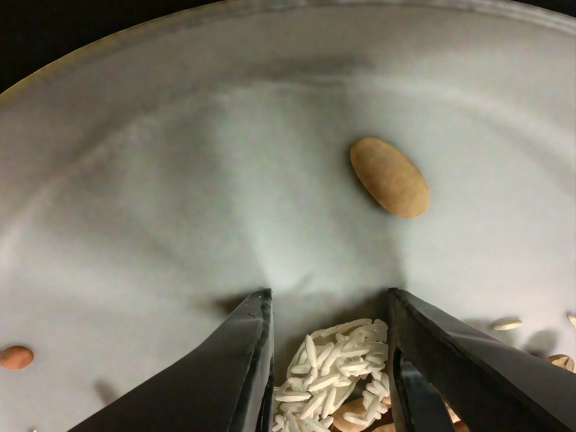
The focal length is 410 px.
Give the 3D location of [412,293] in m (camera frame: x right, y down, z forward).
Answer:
(0.027, 0.017, 0.088)

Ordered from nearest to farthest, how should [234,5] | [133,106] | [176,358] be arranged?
[234,5], [133,106], [176,358]

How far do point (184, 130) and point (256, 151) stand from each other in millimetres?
13

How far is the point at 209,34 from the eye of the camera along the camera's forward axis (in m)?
0.05

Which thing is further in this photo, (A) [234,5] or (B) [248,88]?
(B) [248,88]

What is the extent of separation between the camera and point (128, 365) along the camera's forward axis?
0.318 ft

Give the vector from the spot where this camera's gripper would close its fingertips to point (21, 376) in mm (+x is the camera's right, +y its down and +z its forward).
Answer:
(-72, 16, 8)

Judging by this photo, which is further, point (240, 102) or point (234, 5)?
point (240, 102)

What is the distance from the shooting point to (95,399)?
0.333ft

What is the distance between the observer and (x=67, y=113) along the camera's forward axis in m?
0.06

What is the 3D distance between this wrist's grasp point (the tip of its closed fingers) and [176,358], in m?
0.04

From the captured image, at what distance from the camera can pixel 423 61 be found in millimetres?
64

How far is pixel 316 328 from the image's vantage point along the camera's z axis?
0.303 ft

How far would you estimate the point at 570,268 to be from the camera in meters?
0.09

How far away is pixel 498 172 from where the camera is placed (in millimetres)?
76

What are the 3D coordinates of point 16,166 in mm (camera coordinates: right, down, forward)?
(-44, -8, 67)

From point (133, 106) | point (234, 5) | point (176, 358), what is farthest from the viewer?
point (176, 358)

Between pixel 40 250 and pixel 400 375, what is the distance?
7.6 cm

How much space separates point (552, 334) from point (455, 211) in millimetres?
41

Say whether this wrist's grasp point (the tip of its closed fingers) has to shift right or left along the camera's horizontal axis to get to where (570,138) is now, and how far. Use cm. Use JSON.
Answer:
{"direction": "right", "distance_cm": 4.1}

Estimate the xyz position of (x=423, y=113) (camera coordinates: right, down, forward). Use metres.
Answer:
(0.023, -0.018, 0.072)

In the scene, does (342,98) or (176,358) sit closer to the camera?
(342,98)

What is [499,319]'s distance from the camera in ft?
0.30

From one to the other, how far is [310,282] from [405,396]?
2.8cm

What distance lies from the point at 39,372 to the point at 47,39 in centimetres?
7.5

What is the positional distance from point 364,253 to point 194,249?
0.04 m
